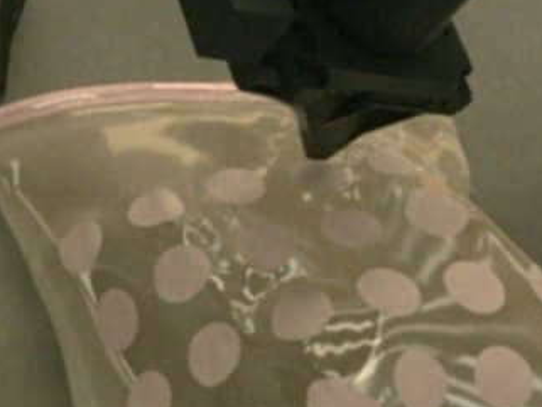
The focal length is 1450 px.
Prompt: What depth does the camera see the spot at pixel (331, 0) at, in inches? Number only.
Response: 21.6

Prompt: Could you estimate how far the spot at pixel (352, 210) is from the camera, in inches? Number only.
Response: 25.2

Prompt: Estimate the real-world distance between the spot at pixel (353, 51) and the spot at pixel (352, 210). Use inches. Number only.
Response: 4.3

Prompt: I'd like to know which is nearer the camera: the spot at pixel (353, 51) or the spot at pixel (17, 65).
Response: spot at pixel (353, 51)

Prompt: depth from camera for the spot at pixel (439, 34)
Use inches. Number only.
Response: 23.1

